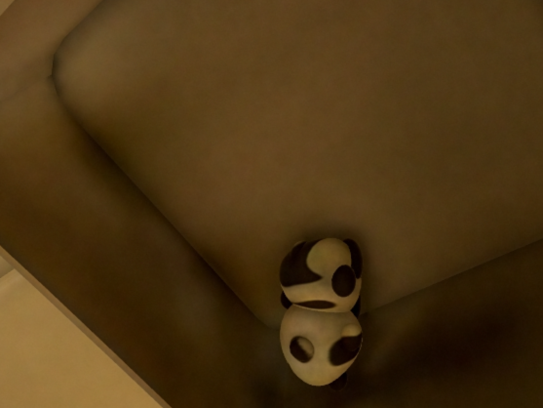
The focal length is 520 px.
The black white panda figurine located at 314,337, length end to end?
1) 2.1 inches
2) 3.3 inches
1
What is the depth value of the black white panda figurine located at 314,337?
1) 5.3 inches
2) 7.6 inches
2
